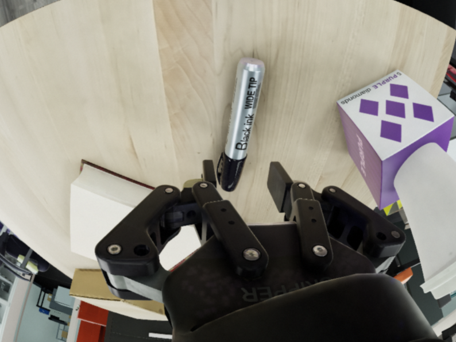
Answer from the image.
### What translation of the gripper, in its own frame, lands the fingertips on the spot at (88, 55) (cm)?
12.4 left, 9.2 up, 2.7 forward

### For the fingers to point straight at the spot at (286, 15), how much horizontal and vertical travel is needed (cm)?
3.4 right, 11.9 up

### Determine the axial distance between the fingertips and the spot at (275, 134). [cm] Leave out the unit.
5.3

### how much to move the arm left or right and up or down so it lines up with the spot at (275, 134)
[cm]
4.2 right, 1.4 up

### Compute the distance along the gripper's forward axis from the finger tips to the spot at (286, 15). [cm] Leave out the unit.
1.4

